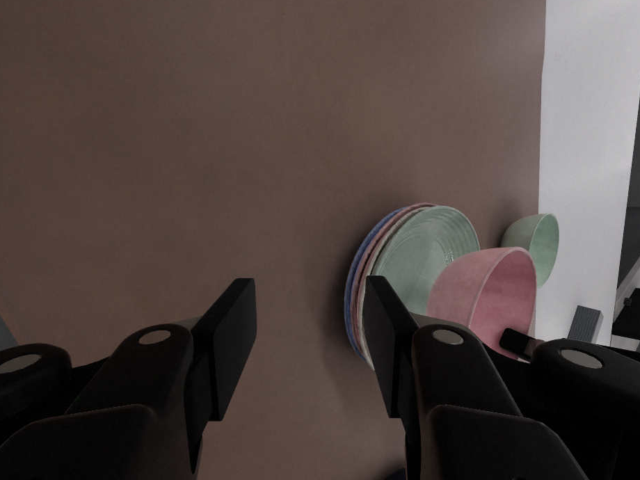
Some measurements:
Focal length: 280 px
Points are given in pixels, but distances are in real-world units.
<question>I want to know how far point (360, 225) is from point (380, 181). Reply in plain English.</question>
<answer>The distance separating point (360, 225) and point (380, 181) is roughly 6 cm.</answer>
<question>Estimate the distance between the camera and point (392, 81). Reply in plain English.</question>
<answer>The z-distance from the camera to point (392, 81) is 32 cm.</answer>
<question>does point (506, 148) sit closer to the lens than point (360, 225) does
Answer yes or no.</question>
<answer>no</answer>
<question>Give the depth of point (377, 197) relative to the camera. Reply in plain English.</question>
<answer>From where the picture was taken, point (377, 197) is about 33 cm away.</answer>
<question>i need the depth for point (181, 177)
Reply in plain English.</question>
<answer>Seen from the camera, point (181, 177) lies at a depth of 22 cm.</answer>
<question>Of point (319, 197) and point (380, 181), which has the smaller depth? Reply in plain English.</question>
<answer>Measured from the camera, the closer of point (319, 197) and point (380, 181) is point (319, 197).</answer>
